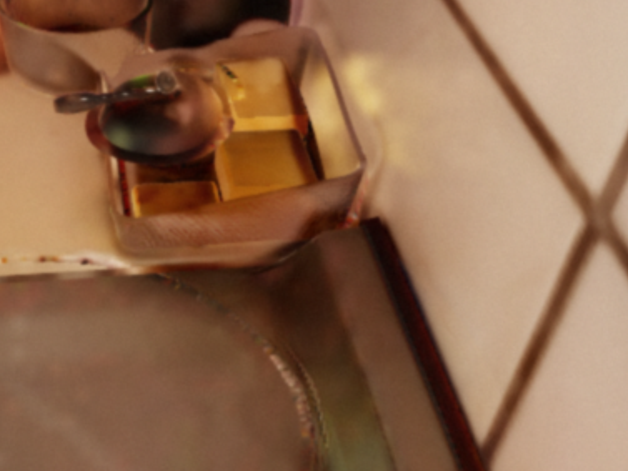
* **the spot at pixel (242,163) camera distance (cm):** 40.2
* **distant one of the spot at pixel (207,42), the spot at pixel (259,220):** spot at pixel (207,42)
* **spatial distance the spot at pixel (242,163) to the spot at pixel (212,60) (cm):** 9.2
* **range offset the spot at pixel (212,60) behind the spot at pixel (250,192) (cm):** 8.1
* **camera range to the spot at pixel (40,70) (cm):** 45.3
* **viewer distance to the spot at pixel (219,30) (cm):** 47.6
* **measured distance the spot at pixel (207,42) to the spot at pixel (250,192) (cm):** 11.3
